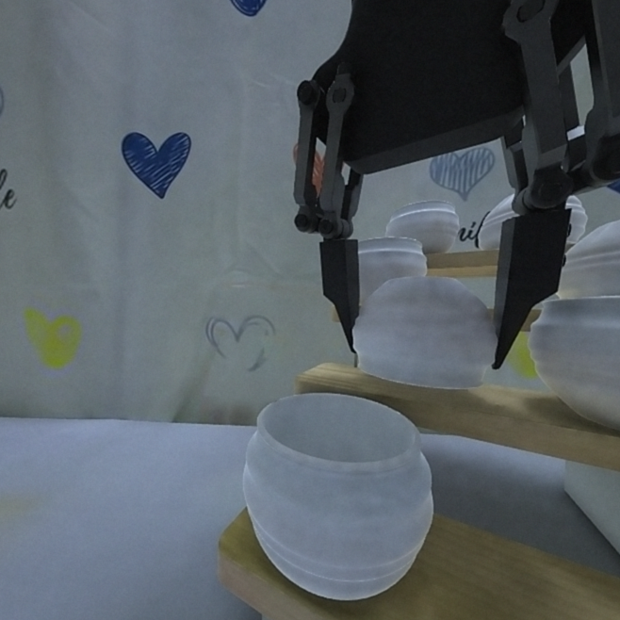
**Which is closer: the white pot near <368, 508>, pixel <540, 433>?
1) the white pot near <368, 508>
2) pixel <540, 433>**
1

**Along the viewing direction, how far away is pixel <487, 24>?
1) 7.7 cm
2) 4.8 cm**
1

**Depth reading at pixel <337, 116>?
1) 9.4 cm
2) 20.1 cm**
1

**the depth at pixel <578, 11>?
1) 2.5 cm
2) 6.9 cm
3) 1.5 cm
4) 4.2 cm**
2

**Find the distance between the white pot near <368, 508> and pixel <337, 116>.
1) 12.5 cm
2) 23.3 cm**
1

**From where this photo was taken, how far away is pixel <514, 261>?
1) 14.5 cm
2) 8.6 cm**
2

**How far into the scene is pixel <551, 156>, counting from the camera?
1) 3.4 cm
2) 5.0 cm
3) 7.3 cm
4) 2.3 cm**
3

